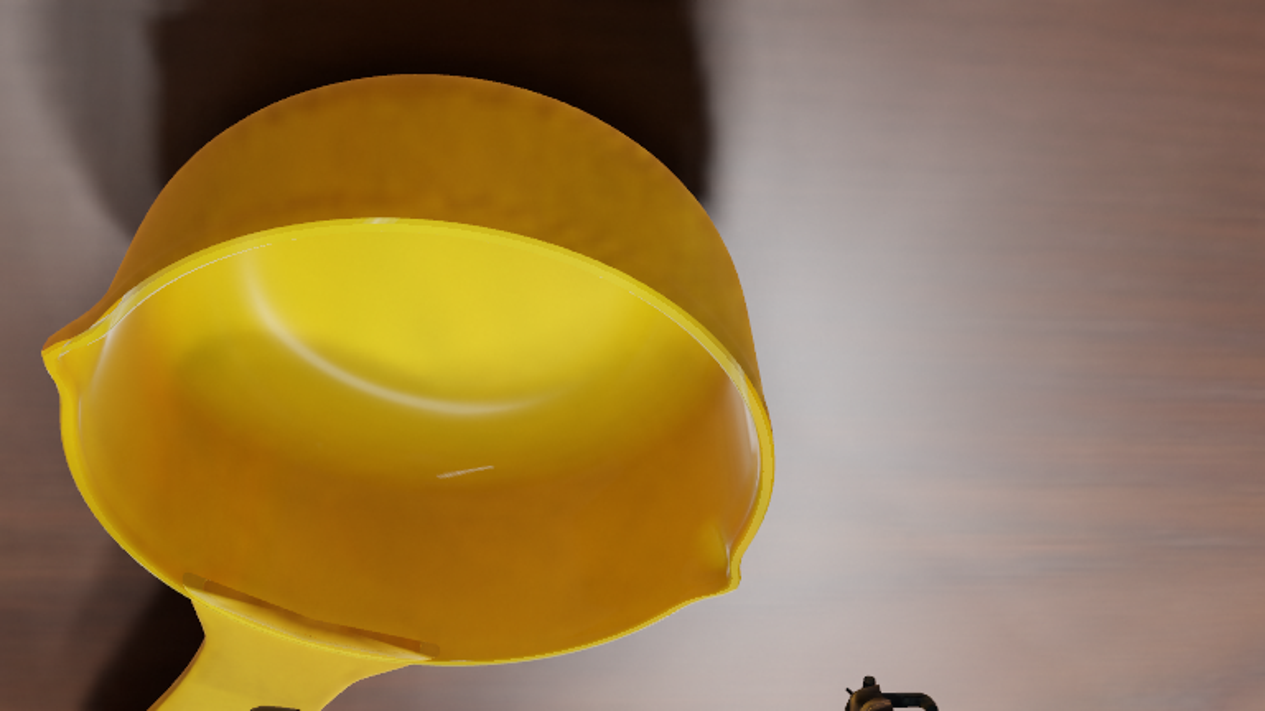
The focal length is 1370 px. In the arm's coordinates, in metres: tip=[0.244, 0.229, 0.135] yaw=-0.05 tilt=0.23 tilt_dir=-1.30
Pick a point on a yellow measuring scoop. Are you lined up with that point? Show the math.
Yellow measuring scoop: pixel (434, 255)
Going straight down, the gripper lands at: (549, 260)
Error right in the picture ≈ -0.012 m
Error up in the picture ≈ 0.000 m
Picture right, in the arm's axes = (cos(yaw), sin(yaw)) = (cos(-0.05), sin(-0.05)) = (0.999, -0.050)
Picture up, in the arm's axes = (-sin(yaw), cos(yaw)) = (0.050, 0.999)
Move = error right * picture right + error up * picture up = -0.012 * (0.999, -0.050) + 0.000 * (0.050, 0.999) = (-0.012, 0.001) m
Target = tip + move = (0.244, 0.229) + (-0.012, 0.001) = (0.232, 0.230) m
Length of the move = sqrt((-0.012)^2 + 0.001^2) = 0.012 m
Lined up (within 0.02 m)? 0.012 < 0.02, so yes
